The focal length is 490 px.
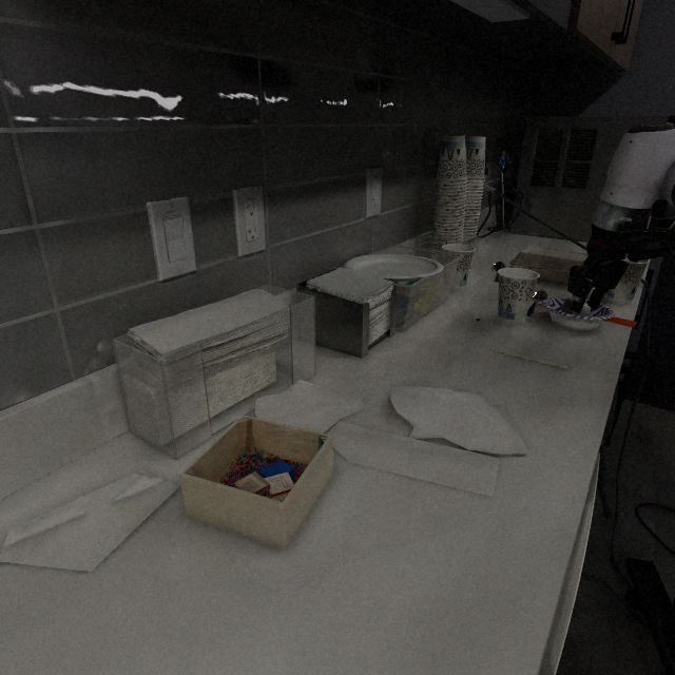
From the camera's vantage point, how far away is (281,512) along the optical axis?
0.504m

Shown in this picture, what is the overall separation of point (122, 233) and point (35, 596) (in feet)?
1.431

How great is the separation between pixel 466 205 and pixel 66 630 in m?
1.355

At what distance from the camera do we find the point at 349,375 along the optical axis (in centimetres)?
88.6

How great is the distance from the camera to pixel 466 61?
1.482 meters

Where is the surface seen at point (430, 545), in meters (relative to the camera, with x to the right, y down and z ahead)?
(0.102, 0.228, 0.532)

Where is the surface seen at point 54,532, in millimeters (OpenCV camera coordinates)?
(-315, 217, 542)

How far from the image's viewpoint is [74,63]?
1.845 ft

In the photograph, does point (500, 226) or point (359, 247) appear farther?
point (500, 226)

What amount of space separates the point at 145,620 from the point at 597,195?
195.0cm

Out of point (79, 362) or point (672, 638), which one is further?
point (672, 638)

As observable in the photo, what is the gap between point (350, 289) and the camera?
3.079 ft

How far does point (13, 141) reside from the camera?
1.735ft

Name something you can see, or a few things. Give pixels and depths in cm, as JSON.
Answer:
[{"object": "wooden box", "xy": [203, 497], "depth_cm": 54.2}, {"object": "napkins", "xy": [334, 283], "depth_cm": 96.3}, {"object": "long white strip", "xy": [381, 450], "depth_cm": 68.0}, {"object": "clear holder", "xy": [175, 390], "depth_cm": 63.1}, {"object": "paper napkin", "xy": [111, 505], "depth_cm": 57.8}]

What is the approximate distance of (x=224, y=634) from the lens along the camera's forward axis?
439 millimetres

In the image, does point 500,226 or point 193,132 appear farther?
point 500,226

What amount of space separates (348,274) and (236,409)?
0.387m

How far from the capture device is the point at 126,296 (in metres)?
0.688
